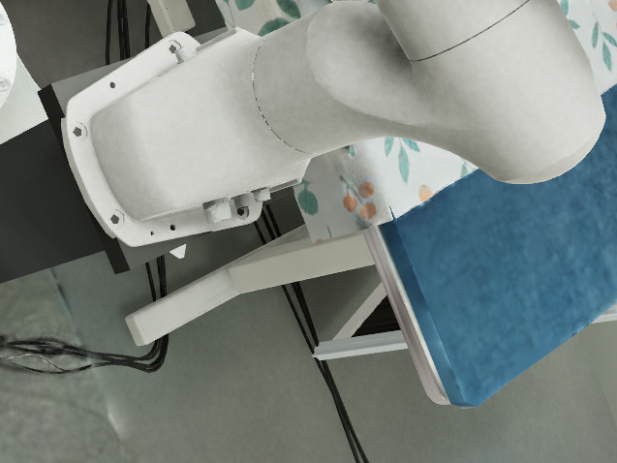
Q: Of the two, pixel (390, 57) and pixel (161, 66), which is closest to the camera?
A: pixel (390, 57)
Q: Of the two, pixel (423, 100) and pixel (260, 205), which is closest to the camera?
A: pixel (423, 100)
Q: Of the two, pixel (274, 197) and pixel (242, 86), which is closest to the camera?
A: pixel (242, 86)
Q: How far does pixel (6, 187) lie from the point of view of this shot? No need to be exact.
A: 48 inches
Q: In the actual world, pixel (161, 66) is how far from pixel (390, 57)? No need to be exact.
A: 10 inches
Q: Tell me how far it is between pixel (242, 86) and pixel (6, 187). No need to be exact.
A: 16 inches
